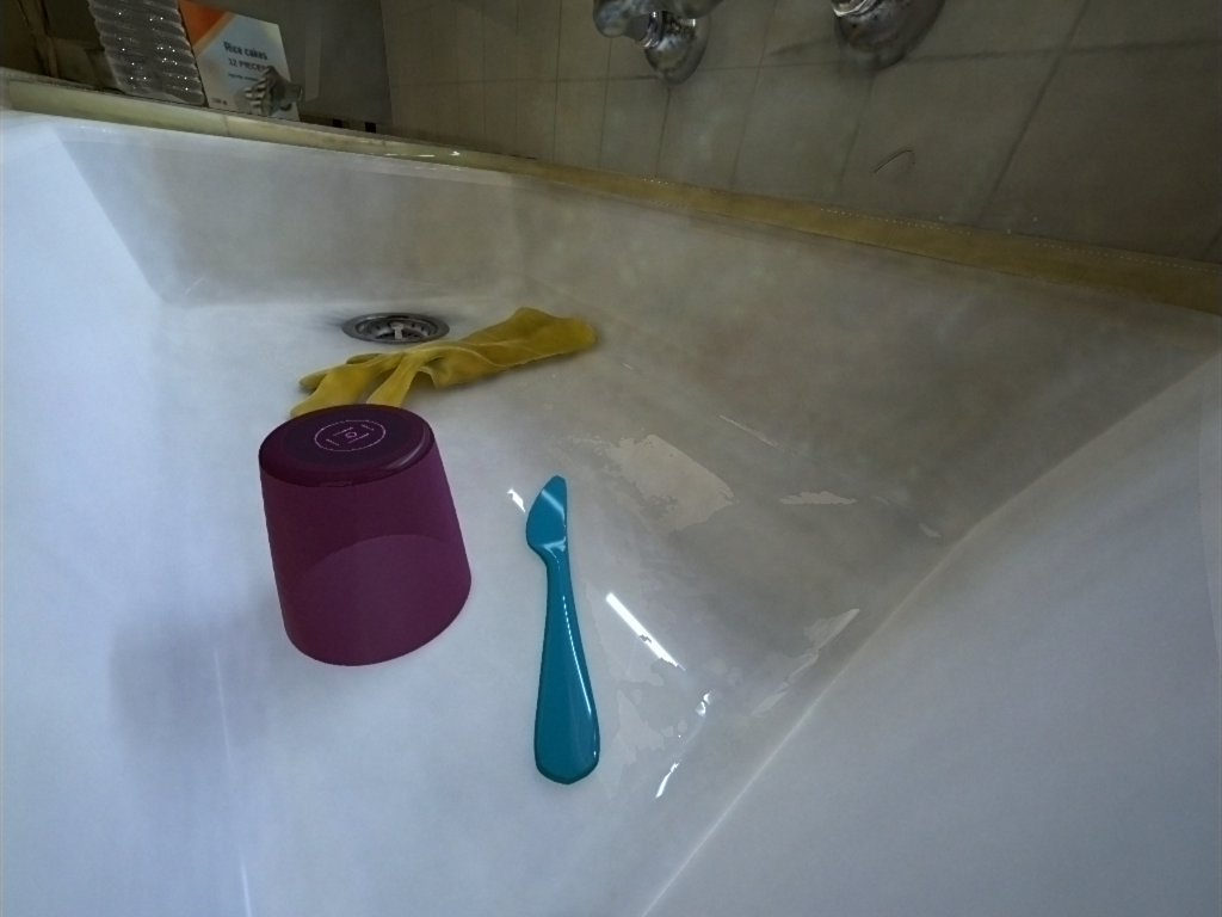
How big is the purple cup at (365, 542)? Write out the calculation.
Physical span ~ 10.2 cm
Opposite edges: (338, 406), (389, 660)
Span in the image = sqrt((389 - 338)**2 + (660 - 406)**2) = 259 px
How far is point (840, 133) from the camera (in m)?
0.361
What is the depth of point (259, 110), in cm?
64.2
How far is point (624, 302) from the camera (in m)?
0.517
